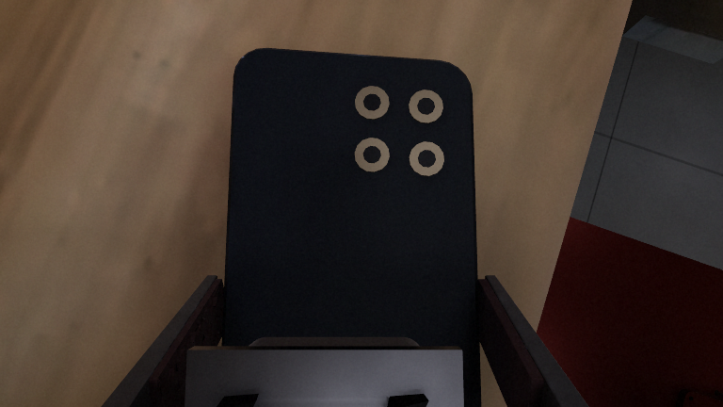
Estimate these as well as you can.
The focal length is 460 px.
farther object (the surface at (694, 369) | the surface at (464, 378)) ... surface at (694, 369)
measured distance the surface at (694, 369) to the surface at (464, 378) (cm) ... 77.1
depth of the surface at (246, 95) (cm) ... 16.7
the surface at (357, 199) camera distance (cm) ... 16.2
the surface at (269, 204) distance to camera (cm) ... 16.2
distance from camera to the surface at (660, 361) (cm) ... 72.3
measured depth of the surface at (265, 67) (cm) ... 16.8
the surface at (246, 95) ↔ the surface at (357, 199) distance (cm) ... 5.5
